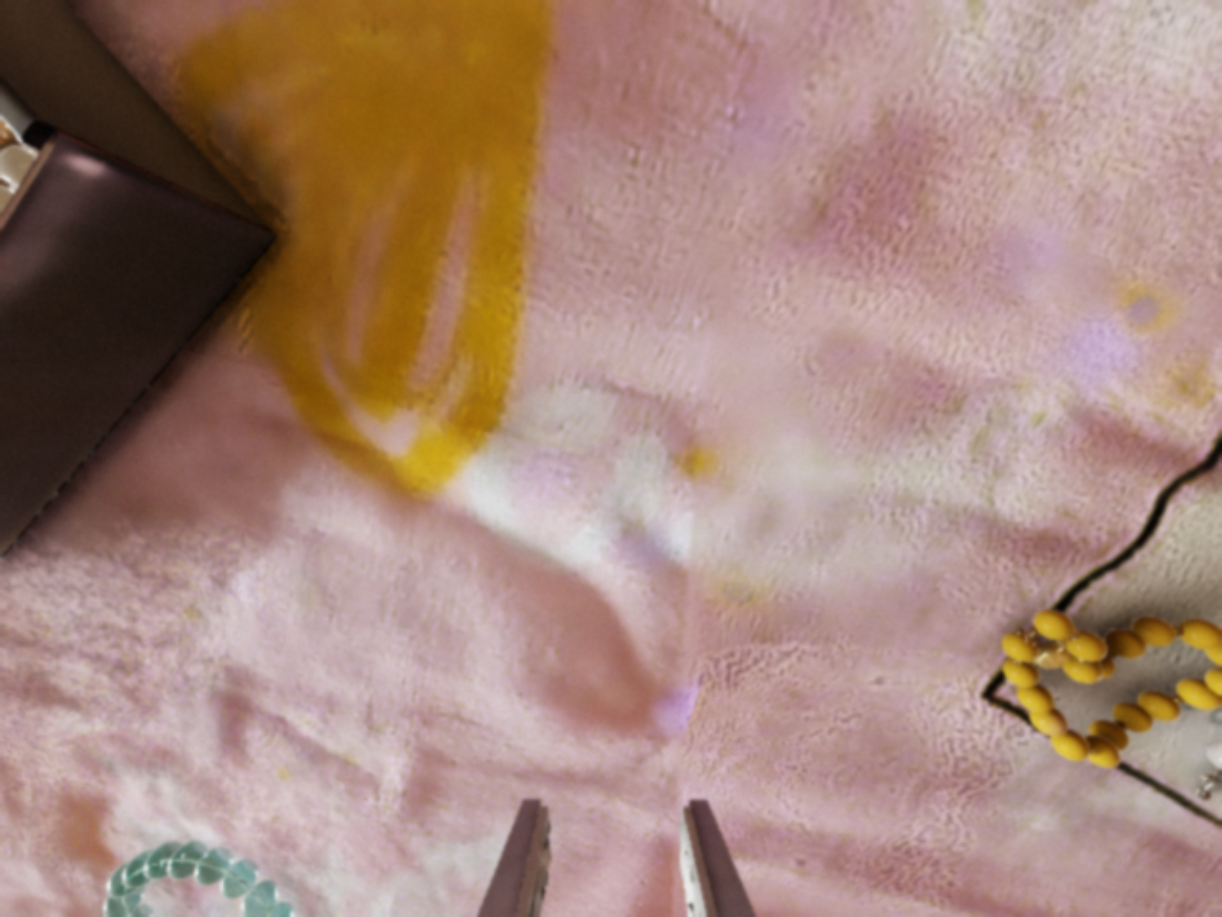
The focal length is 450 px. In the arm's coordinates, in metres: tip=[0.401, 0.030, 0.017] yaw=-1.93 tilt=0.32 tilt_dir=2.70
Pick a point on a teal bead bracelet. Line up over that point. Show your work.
Teal bead bracelet: at (201, 866)
Going straight down, the gripper lands at: (617, 711)
Error right in the picture ≈ -0.153 m
Error up in the picture ≈ -0.073 m
Picture right, in the arm's axes = (cos(yaw), sin(yaw)) = (cos(-1.93), sin(-1.93)) = (-0.352, -0.936)
Picture up, in the arm's axes = (-sin(yaw), cos(yaw)) = (0.936, -0.352)
Move = error right × picture right + error up × picture up = -0.153 × (-0.352, -0.936) + (-0.073) × (0.936, -0.352) = (-0.014, 0.169) m
Goal = tip + move = (0.401, 0.030) + (-0.014, 0.169) = (0.387, 0.199) m
Length of the move = √((-0.014)² + 0.169²) = 0.170 m
Lined up already (within 0.02 m)? 0.170 ≥ 0.02, so no
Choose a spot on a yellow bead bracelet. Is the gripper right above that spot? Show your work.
Yellow bead bracelet: at (1096, 654)
Going straight down, the gripper lands at: (617, 711)
Error right in the picture ≈ 0.130 m
Error up in the picture ≈ 0.033 m
Picture right, in the arm's axes = (cos(yaw), sin(yaw)) = (cos(-1.93), sin(-1.93)) = (-0.352, -0.936)
Picture up, in the arm's axes = (-sin(yaw), cos(yaw)) = (0.936, -0.352)
Move = error right × picture right + error up × picture up = 0.130 × (-0.352, -0.936) + 0.033 × (0.936, -0.352) = (-0.015, -0.133) m
Goal = tip + move = (0.401, 0.030) + (-0.015, -0.133) = (0.386, -0.103) m
Length of the move = √((-0.015)² + (-0.133)²) = 0.134 m
Lined up (within 0.02 m)? 0.134 ≥ 0.02, so no
